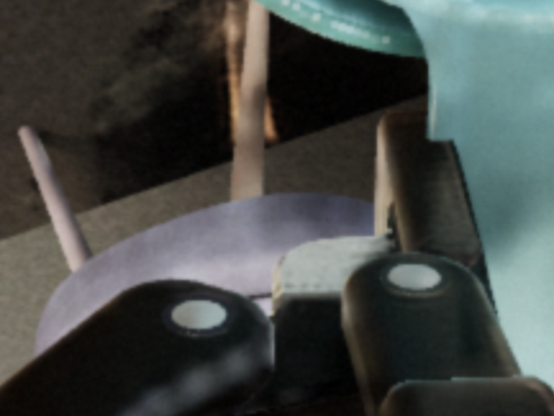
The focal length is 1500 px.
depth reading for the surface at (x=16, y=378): 11.2 centimeters
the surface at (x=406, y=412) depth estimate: 10.1 centimeters
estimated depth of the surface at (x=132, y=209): 193.2 centimeters
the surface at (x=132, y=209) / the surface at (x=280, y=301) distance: 180.8 centimeters
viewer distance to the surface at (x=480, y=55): 15.3 centimeters
